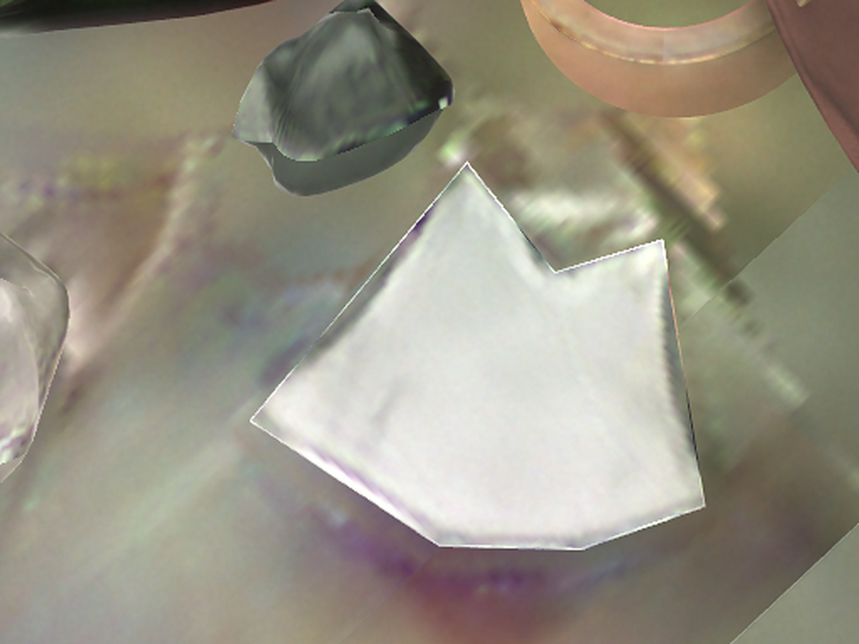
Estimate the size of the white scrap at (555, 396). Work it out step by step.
Physical size ≈ 11.9 cm
Edge pixels: (371, 275), (704, 495)
Size in the image = √((704 - 371)² + (495 - 275)²) = 399 px
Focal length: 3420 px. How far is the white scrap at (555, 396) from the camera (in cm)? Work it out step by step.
Depth = focal length · physical size / size in the image = 3420 · 11.9 / 399 = 102.0 cm
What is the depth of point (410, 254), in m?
1.010
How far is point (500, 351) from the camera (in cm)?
99.7
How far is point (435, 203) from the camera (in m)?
1.013
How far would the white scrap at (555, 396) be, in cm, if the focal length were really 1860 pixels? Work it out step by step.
Depth = focal length · physical size / size in the image = 1860 · 11.9 / 399 = 55.5 cm
